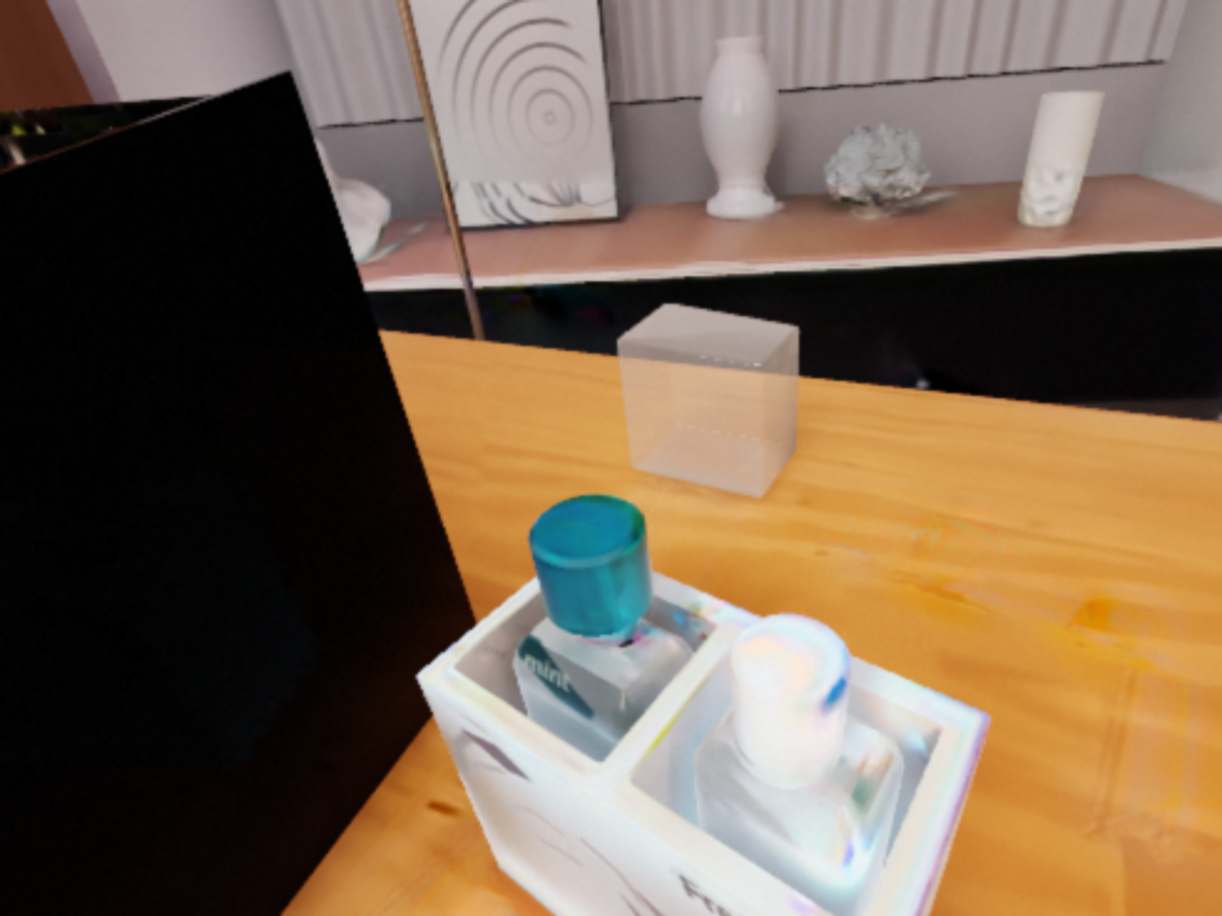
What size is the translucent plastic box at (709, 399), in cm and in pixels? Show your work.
Physical size ≈ 10.6 cm
Endpoints: (622, 384), (796, 414)
Size in pixels = sqrt((796 - 622)^2 + (414 - 384)^2) = 177 px
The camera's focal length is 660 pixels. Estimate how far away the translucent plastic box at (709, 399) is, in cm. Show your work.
Distance from the camera = focal length * physical size / size in pixels = 660 * 10.6 / 177 = 39.5 cm
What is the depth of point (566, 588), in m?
0.149
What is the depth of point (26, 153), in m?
0.205
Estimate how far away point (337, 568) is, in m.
0.217
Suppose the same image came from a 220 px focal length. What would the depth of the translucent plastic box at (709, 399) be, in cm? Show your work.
Distance from the camera = focal length * physical size / size in pixels = 220 * 10.6 / 177 = 13.2 cm
